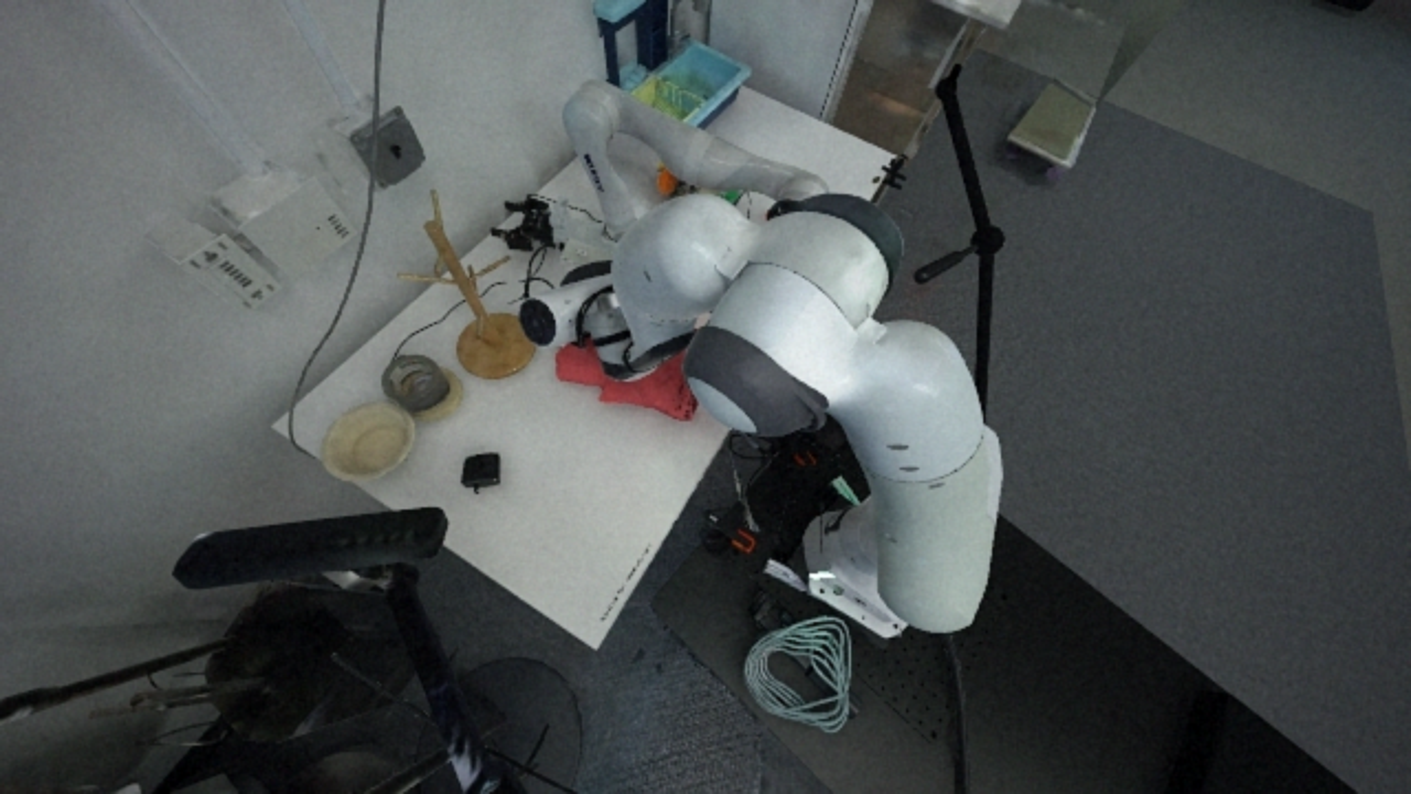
- Which is farther out, the cream bowl near (380, 437) or the toy dish rack near (651, 89)? Use a full sentence.
- As for the cream bowl near (380, 437) and the toy dish rack near (651, 89), the farther away is the toy dish rack.
- Can you estimate how wide the grey duct tape roll near (397, 367) actually is? Roughly is fine. Use a full sentence.
- The estimated width of the grey duct tape roll near (397, 367) is 5 inches.
